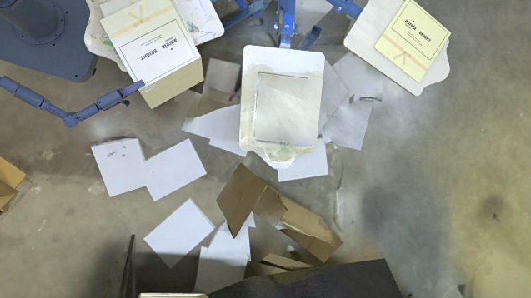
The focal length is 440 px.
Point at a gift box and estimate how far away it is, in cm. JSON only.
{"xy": [144, 23], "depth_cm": 185.7}
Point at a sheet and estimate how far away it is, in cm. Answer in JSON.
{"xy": [208, 114], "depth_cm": 282.6}
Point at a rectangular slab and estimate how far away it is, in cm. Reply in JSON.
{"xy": [121, 4], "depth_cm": 185.6}
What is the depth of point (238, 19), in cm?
250.9
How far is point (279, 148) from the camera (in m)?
1.98
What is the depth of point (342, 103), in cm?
305.9
